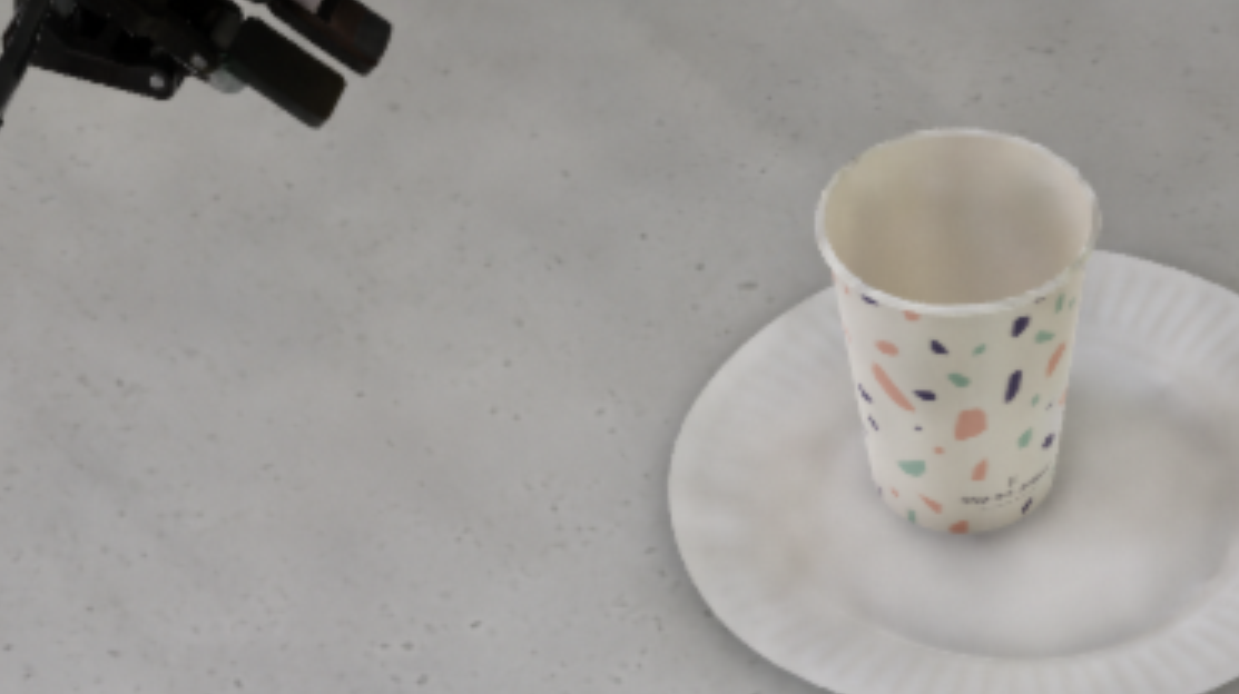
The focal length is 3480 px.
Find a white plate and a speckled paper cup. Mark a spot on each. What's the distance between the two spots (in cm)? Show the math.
White plate: at (1180, 482), depth ≈ 114.4 cm
Speckled paper cup: at (973, 405), depth ≈ 108.6 cm
Gap across the image ≈ 7.8 cm
Depth gap = 114.4 - 108.6 = 5.8 cm
Straight-line distance = sqrt(gap across the image^2 + depth gap^2) = sqrt(7.8^2 + 5.8^2) = 9.7 cm
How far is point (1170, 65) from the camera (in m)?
1.317
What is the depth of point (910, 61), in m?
1.330
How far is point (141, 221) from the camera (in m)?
1.289
